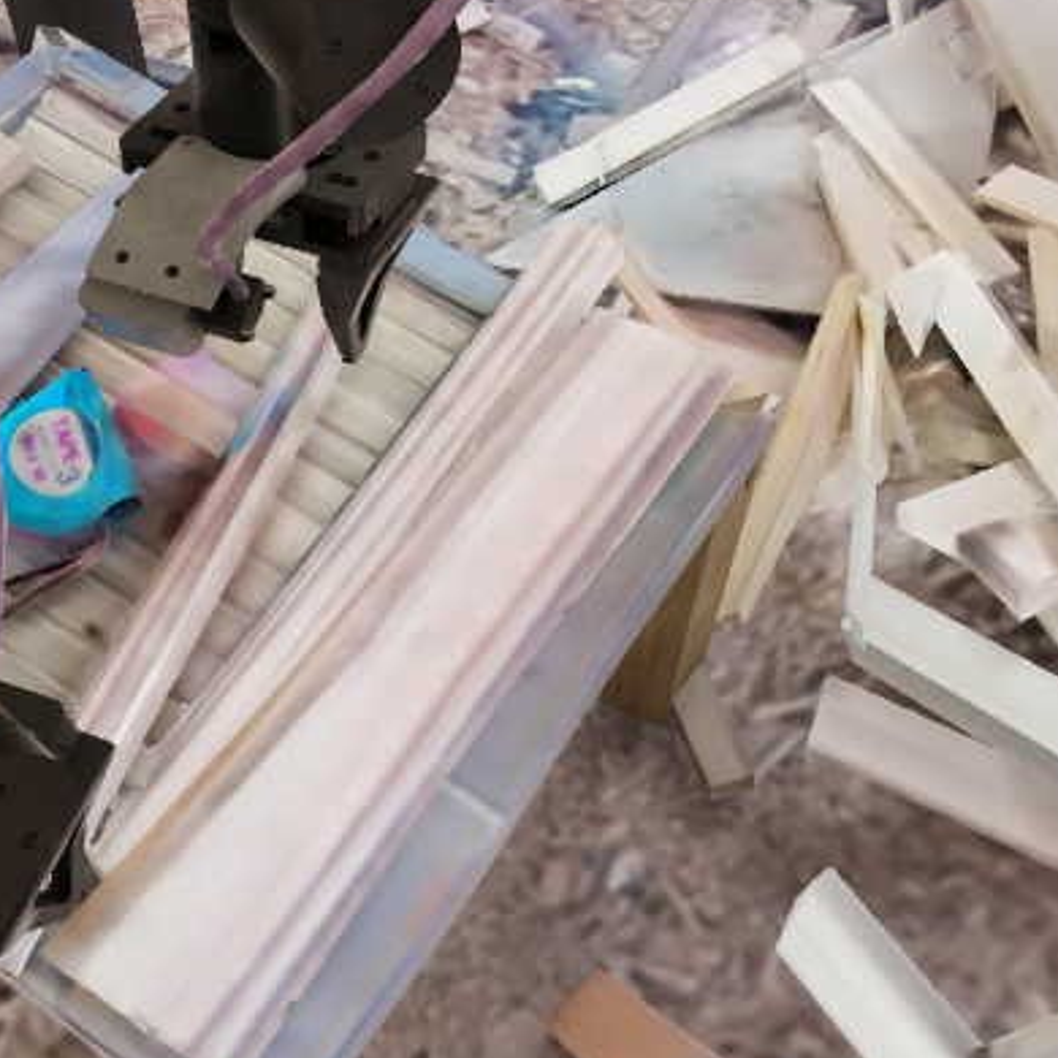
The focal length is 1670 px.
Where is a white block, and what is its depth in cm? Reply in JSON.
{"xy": [565, 188], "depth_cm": 123.7}
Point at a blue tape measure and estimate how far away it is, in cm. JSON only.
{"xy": [63, 424], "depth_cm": 66.4}
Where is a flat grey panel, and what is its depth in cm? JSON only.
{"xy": [774, 237], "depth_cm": 117.0}
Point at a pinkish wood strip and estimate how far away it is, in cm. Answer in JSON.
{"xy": [188, 592], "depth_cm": 65.5}
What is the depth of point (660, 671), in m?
0.902
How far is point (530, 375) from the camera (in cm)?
71.2
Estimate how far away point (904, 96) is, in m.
1.222
